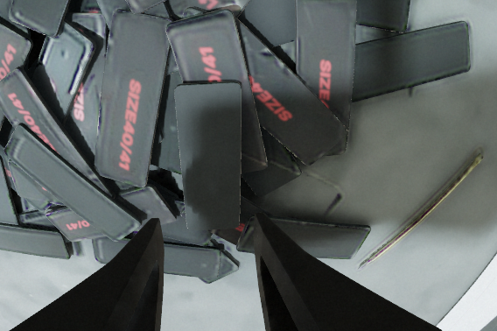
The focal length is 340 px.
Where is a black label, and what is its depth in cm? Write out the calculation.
Location: (213, 195)
Opposite edges: (180, 155), (240, 155)
Apparent size = 240 - 180 = 60 px
Physical size ~ 2.3 cm
Depth = focal length * physical size / apparent size = 340 * 2.3 / 60 = 13.0 cm
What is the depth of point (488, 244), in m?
0.156
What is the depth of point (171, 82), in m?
0.126
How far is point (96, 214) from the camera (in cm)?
14.2
